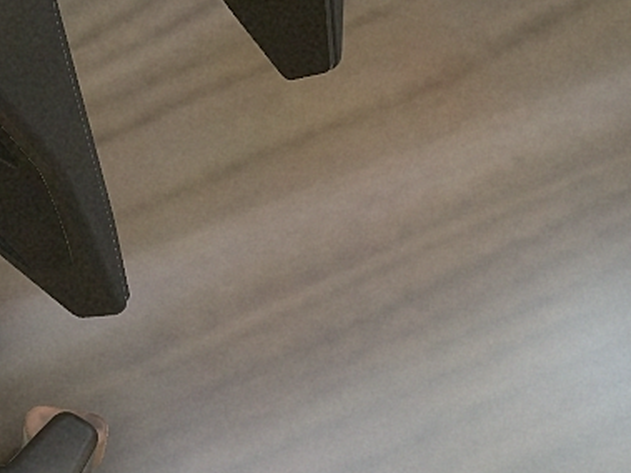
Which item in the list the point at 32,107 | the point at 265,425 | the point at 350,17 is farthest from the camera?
the point at 350,17

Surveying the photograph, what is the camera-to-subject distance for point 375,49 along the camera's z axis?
463 millimetres

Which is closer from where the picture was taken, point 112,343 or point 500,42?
point 112,343

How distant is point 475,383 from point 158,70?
83 millimetres

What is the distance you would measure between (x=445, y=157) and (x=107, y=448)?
0.09m

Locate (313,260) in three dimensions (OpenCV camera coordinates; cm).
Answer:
(0.0, 0.4, 44.3)

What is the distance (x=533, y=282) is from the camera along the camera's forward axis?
44.8cm

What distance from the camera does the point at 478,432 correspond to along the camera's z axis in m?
0.43

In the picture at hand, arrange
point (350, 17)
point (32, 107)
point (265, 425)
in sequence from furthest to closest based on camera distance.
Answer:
point (350, 17) > point (265, 425) > point (32, 107)

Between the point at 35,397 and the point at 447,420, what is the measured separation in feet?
0.24

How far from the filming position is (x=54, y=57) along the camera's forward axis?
28.2cm

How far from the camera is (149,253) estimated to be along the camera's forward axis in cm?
43.8

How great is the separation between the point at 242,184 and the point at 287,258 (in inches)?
0.66

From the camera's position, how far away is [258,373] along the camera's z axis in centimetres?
43.2

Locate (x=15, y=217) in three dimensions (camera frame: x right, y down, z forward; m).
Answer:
(-0.039, -0.002, 0.318)

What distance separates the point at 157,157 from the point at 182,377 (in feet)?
0.14

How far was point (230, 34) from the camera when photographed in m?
0.46

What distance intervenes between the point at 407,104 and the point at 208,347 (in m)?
0.06

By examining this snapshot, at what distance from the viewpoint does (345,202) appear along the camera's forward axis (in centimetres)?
44.9

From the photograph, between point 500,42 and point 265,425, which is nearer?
point 265,425

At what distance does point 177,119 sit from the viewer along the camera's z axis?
451mm

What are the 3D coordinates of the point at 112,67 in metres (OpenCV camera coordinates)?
(-0.038, -0.031, 0.453)

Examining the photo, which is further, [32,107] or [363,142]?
[363,142]
